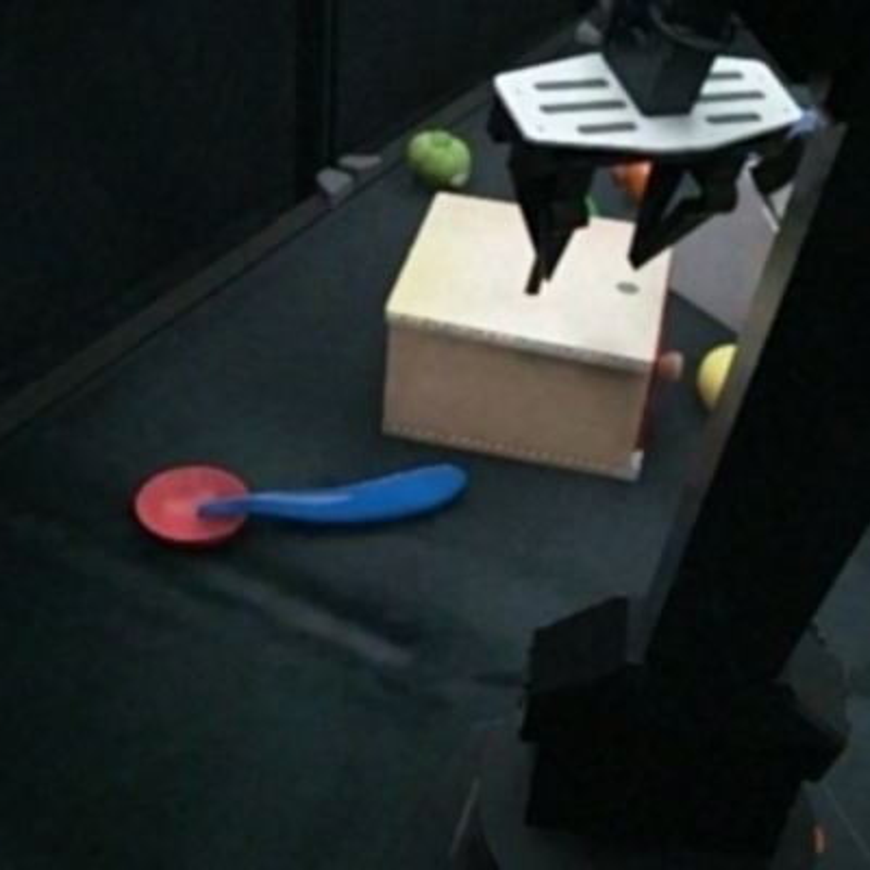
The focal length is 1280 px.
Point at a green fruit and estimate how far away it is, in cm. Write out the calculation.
Position in the image: (444, 172)
Edges: (413, 139), (465, 178)
Size in pixels = √((465 − 413)² + (178 − 139)²) = 65 px
Actual size ≈ 4.9 cm
Distance = focal length × actual size ÷ size in pixels = 1280 × 4.9 ÷ 65 = 96.5 cm
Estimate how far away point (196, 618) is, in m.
0.61
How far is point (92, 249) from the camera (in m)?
0.85
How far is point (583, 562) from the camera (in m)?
0.67
